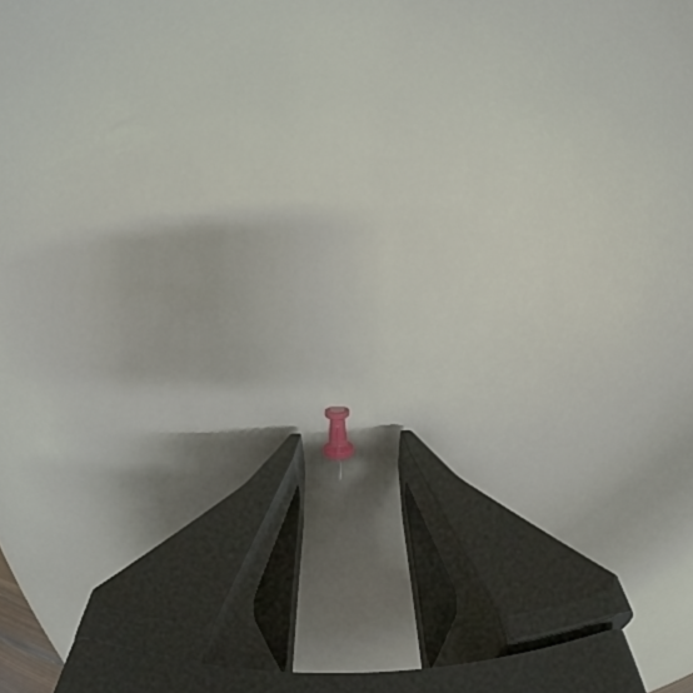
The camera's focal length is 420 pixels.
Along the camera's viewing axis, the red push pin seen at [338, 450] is 4.5 in out.
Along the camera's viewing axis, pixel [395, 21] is 3.5 in out.
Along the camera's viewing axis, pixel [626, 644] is 1.3 in out.
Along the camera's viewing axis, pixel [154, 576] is 1.9 in out.
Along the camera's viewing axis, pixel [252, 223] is 4.1 in out.
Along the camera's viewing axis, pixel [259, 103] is 3.7 in out.
